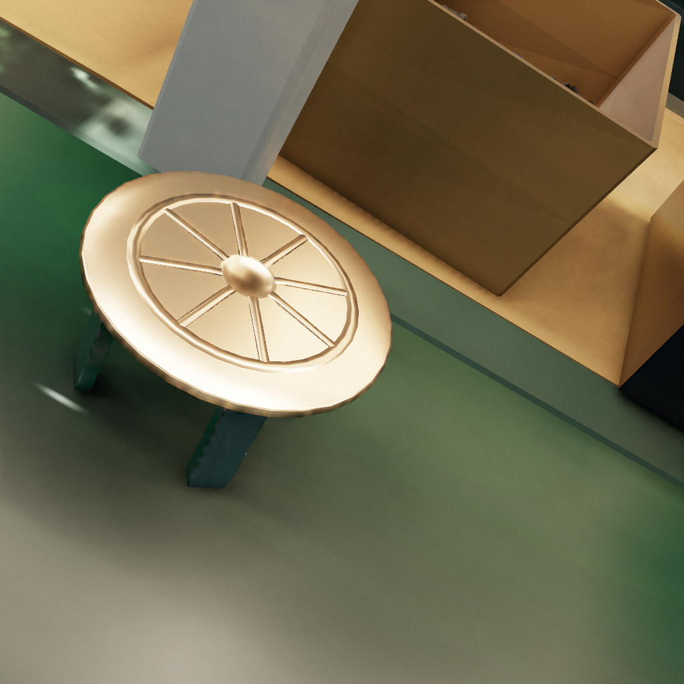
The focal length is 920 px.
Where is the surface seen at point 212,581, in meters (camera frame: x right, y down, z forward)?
(-0.041, 0.076, 0.295)

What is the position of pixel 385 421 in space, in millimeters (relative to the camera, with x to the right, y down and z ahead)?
(18, 32, 376)

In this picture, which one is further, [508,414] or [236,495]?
[508,414]

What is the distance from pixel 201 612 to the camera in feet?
0.94

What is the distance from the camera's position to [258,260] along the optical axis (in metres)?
0.31

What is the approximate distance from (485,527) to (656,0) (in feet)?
1.20

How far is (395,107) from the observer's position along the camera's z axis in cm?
43.3

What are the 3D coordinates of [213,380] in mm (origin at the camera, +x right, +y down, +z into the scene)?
(-38, 11, 270)

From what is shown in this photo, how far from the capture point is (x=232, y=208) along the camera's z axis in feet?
1.07

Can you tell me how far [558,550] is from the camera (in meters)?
0.37

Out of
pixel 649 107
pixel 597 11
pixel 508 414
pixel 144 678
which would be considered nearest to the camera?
pixel 144 678

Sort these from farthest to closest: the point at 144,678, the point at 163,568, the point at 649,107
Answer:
the point at 649,107, the point at 163,568, the point at 144,678

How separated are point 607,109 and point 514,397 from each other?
0.23 meters

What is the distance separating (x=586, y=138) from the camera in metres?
0.42

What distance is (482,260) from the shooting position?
45.6cm

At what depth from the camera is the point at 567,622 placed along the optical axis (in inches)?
13.61

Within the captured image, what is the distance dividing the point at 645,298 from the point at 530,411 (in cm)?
12.2

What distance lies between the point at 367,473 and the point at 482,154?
16.8 cm

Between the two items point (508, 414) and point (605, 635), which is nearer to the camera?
point (605, 635)

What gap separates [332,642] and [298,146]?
252mm

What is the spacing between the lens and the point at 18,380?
1.030 feet

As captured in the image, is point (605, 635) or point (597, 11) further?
point (597, 11)

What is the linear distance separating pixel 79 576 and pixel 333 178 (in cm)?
24.9
